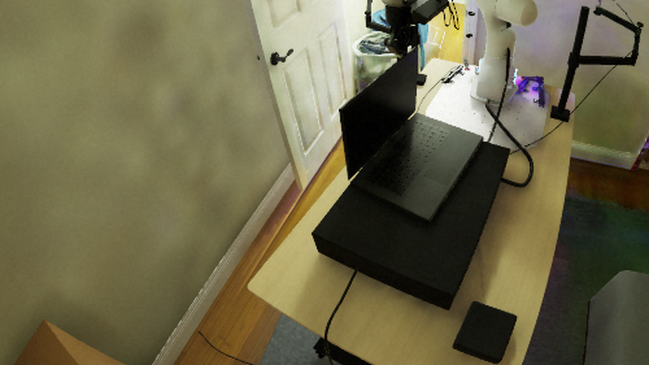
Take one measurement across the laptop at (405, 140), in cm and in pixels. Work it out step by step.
Physical span: about 32.8 cm
Edge pixels: (363, 89), (448, 194)
Span in the image = sqrt((448 - 363)^2 + (194 - 89)^2) = 135 px
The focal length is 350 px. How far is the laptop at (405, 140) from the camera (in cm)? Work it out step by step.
Depth = focal length * physical span / span in the image = 350 * 32.8 / 135 = 85.0 cm
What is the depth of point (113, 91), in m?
0.950
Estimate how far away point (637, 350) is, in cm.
72.2
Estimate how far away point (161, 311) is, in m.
1.250
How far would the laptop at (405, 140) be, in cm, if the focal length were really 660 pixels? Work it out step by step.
Depth = focal length * physical span / span in the image = 660 * 32.8 / 135 = 160.4 cm
